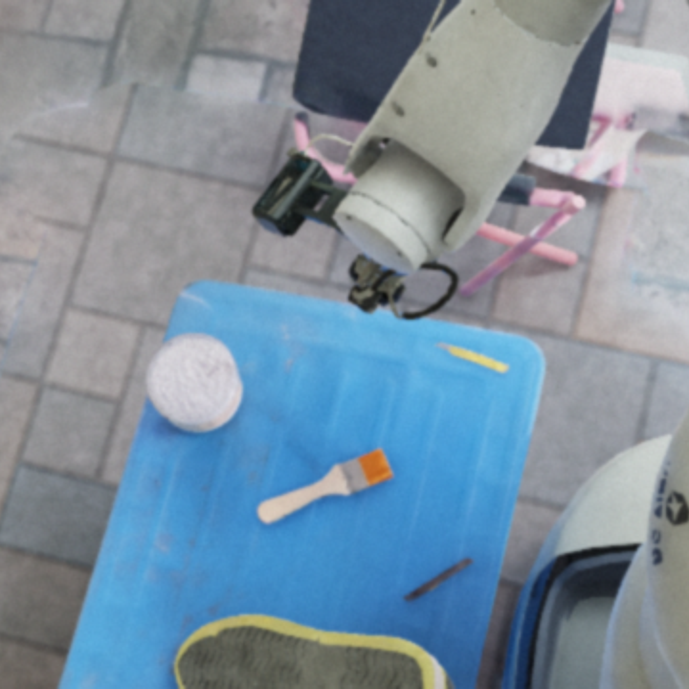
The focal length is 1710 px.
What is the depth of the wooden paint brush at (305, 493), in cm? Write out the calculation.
Actual size ≈ 13.9 cm
Edge pixels: (256, 512), (388, 463)
Size in pixels = √((388 − 256)² + (512 − 463)²) = 141 px
Depth = focal length × actual size / size in pixels = 1710 × 13.9 / 141 = 168.6 cm
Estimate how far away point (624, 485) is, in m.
1.844
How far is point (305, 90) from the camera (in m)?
2.082
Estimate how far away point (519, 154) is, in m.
1.192
